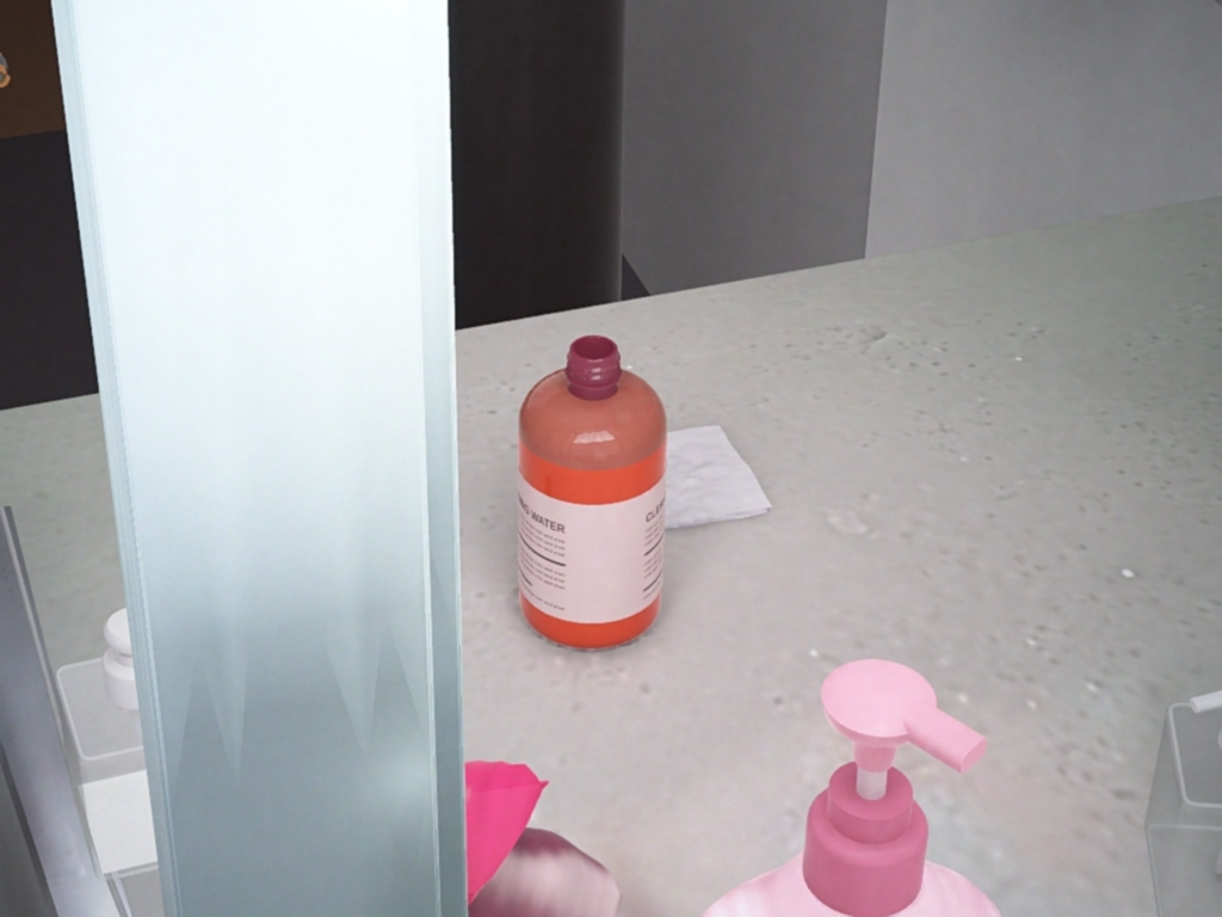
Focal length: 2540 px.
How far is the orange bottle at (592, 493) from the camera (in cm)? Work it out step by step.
Real span ≈ 15.4 cm
Edges: (592, 335), (592, 649)
Span in pixels = 649 − 335 = 314 px
Depth = focal length × real span ÷ span in pixels = 2540 × 15.4 ÷ 314 = 124.6 cm
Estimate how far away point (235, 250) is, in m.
0.424
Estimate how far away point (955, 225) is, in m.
2.179
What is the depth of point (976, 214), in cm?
213.6
